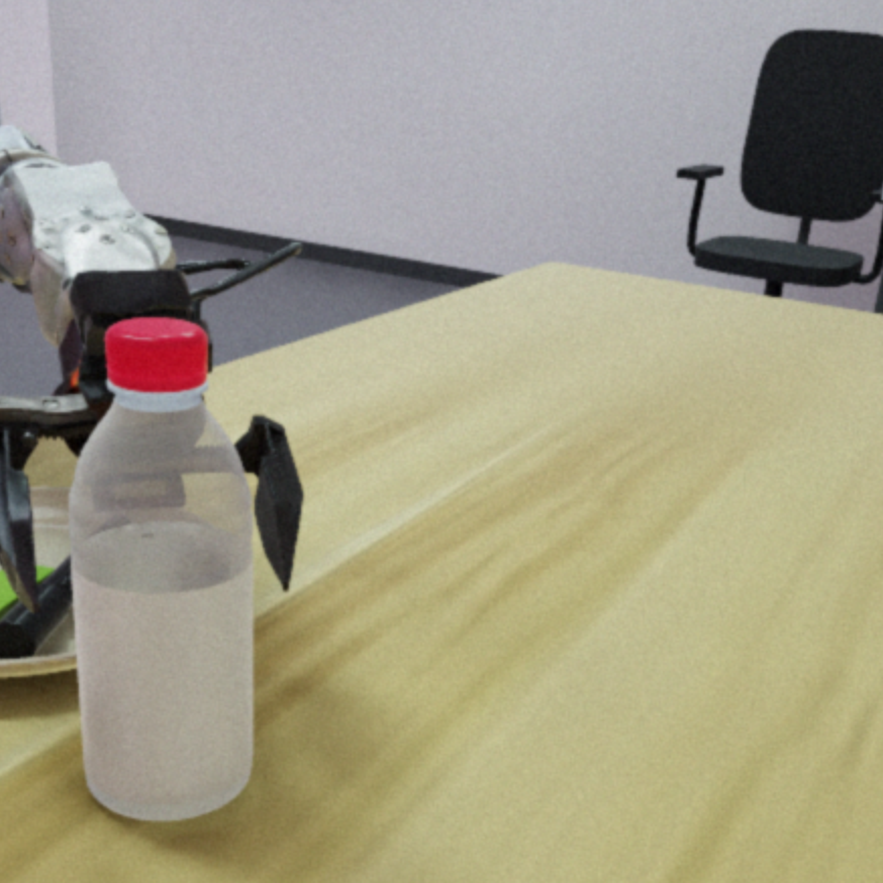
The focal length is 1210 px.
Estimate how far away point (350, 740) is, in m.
0.480
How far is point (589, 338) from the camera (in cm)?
114.8
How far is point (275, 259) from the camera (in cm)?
54.6
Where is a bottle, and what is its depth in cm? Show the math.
Pixel: (197, 599)
Opposite edges: (160, 391), (160, 819)
Apparent size = 819 - 391 = 428 px
Physical size ≈ 14.8 cm
Depth = focal length * physical size / apparent size = 1210 * 14.8 / 428 = 41.8 cm
